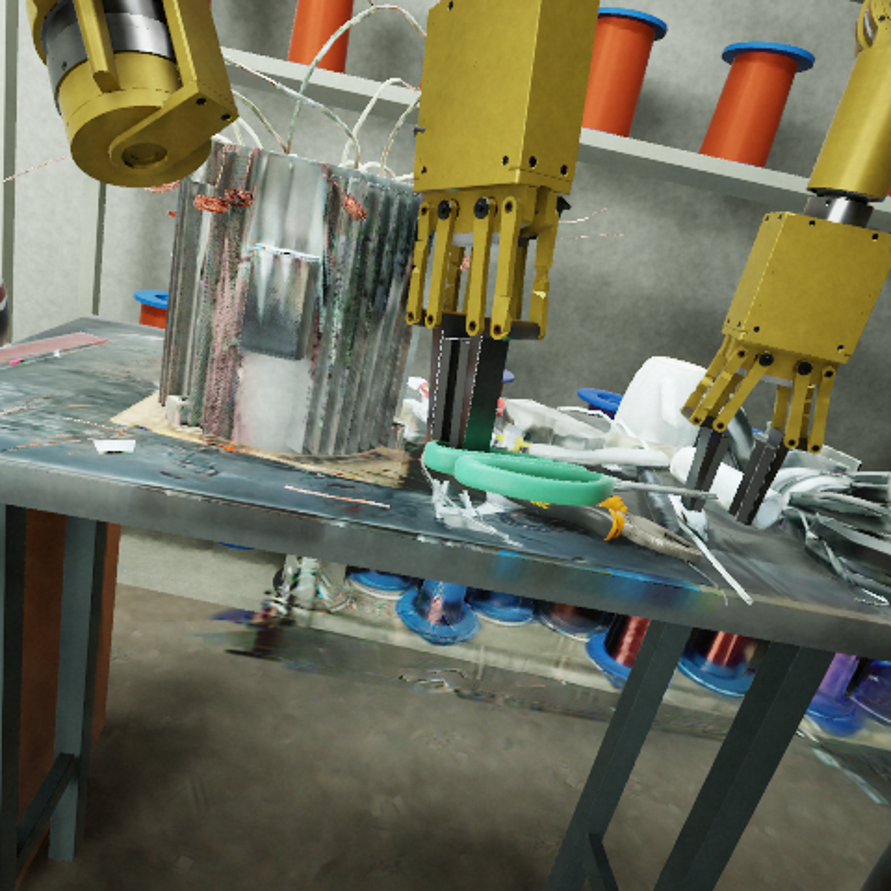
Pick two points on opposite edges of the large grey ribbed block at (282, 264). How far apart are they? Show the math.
Real span ≈ 22.8 cm
Opposite edges: (277, 450), (286, 154)
Apparent span = sqrt((286 - 277)^2 + (450 - 154)^2) = 296 px
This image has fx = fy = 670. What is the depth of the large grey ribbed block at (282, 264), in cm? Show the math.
Depth = focal length * real span / apparent span = 670 * 22.8 / 296 = 51.6 cm
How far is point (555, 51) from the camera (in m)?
0.31
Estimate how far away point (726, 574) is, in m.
0.51
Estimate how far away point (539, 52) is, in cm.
30.2
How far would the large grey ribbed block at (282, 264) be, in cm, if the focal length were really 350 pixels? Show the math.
Depth = focal length * real span / apparent span = 350 * 22.8 / 296 = 27.0 cm
